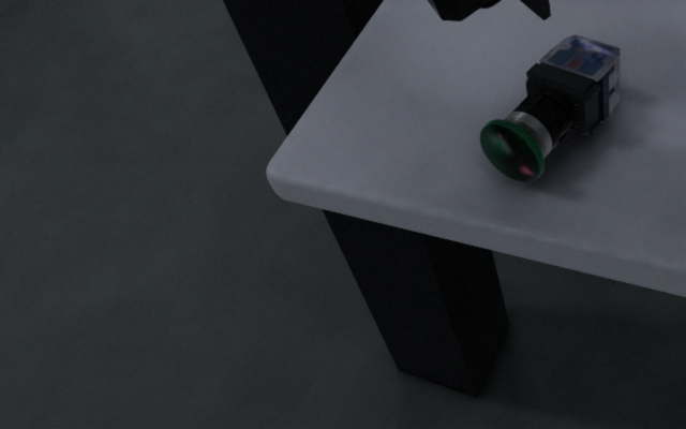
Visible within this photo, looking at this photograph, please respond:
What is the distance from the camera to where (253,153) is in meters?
1.737

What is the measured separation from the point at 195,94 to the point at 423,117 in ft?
5.098

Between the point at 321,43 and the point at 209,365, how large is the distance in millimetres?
831

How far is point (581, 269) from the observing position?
39.4 centimetres

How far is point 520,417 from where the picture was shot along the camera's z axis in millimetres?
1170

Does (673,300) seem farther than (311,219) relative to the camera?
No

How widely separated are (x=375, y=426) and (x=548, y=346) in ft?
0.991

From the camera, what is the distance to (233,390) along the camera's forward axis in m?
1.348

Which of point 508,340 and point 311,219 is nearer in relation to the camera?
point 508,340

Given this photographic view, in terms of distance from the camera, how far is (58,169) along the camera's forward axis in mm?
1908

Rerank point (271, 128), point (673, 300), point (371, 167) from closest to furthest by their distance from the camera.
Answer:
point (371, 167), point (673, 300), point (271, 128)

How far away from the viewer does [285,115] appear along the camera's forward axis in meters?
0.846

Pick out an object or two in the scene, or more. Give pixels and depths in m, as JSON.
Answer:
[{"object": "green button", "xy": [576, 99], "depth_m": 0.402}]

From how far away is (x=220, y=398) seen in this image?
53.00 inches

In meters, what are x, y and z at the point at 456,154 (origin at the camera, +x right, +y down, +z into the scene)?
(0.065, -0.034, 0.441)

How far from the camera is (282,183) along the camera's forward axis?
0.475 meters

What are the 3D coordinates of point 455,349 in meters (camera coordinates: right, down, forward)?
(0.160, 0.192, 1.106)

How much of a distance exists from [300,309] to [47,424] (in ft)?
1.668
